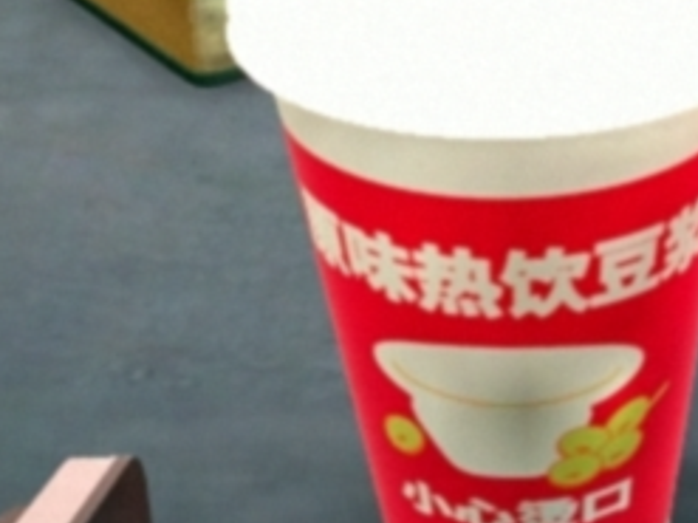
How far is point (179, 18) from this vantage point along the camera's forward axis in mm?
423

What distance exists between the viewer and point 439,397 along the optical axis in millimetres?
197

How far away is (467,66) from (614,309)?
45 millimetres

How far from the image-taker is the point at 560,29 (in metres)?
0.158

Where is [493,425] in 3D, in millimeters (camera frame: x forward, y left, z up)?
(197, -22, -25)

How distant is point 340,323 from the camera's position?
8.20 inches

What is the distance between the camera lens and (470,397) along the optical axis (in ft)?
0.638

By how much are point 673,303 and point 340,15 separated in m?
0.066

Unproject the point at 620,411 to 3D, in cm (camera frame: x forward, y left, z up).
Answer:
(19.8, -4.1, -2.3)

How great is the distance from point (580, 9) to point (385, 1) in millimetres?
23

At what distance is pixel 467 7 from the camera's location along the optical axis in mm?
158

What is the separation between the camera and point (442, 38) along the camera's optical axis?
0.525ft

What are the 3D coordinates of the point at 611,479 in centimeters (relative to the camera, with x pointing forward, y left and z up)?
(20.7, -4.2, -3.5)

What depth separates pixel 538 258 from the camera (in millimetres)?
176

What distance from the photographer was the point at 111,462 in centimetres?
14.2

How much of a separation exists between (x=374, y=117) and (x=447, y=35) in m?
0.014
